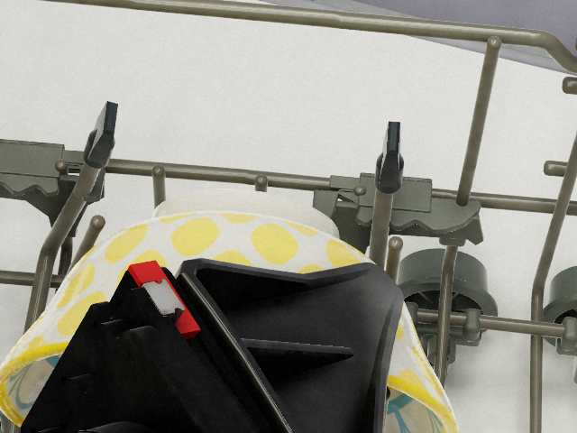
Where along the depth axis is the spot at pixel <158, 292>, counting from the camera (cm)?
Answer: 50.4
Where along the depth axis is the grey metal dish rack seen at <378, 213>, counting from the camera (cm)?
Answer: 66.0
Where along the depth axis is the spot at pixel <25, 170>, counting from the camera (cm)?
Answer: 67.0
Where along the depth axis is the spot at pixel <273, 250>, counting from the camera (cm)?
Answer: 58.0
Where along the depth axis is the spot at pixel <4, 253>, counting from the camera (cm)?
Answer: 75.3
Where along the depth axis is the spot at pixel <91, 231>, counting from the camera (cm)?
Answer: 61.9
Need depth of the spot at pixel <219, 199> from the camera. Report lengths in cm.
Answer: 60.8
What depth does the camera see the spot at pixel <161, 330> at (cm)?
Answer: 49.7
